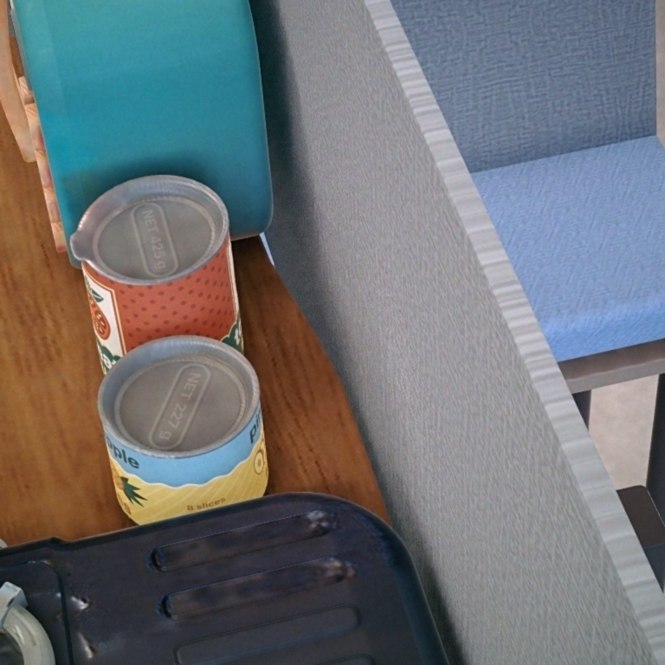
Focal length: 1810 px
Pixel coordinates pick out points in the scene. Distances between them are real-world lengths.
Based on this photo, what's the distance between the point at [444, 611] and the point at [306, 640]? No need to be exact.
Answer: It comes to 6 cm.
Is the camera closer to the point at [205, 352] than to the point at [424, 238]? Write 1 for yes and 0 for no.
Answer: 0
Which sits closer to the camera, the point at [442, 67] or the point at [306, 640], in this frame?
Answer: It looks like the point at [306, 640] is nearer.
